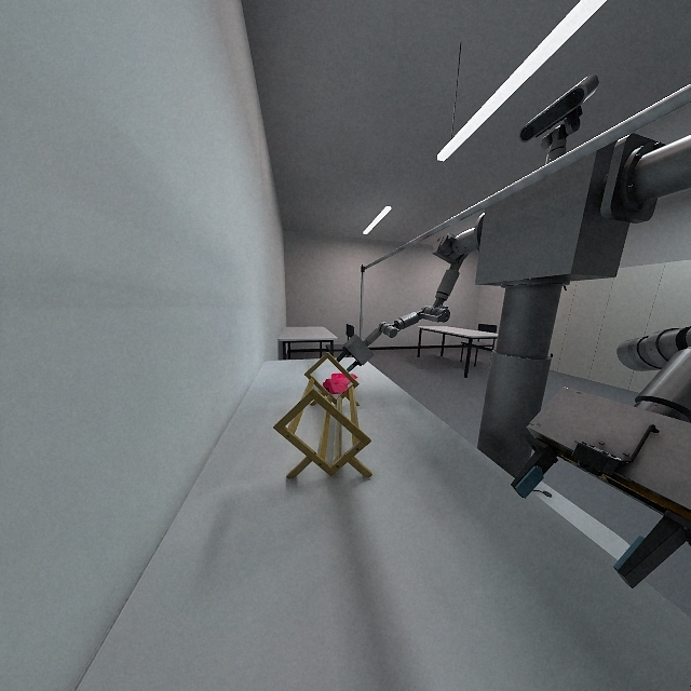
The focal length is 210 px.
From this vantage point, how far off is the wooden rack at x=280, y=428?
49.6 centimetres.
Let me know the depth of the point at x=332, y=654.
26.0 centimetres.
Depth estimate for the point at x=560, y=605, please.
30.8 centimetres.
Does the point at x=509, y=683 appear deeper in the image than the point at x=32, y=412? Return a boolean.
True
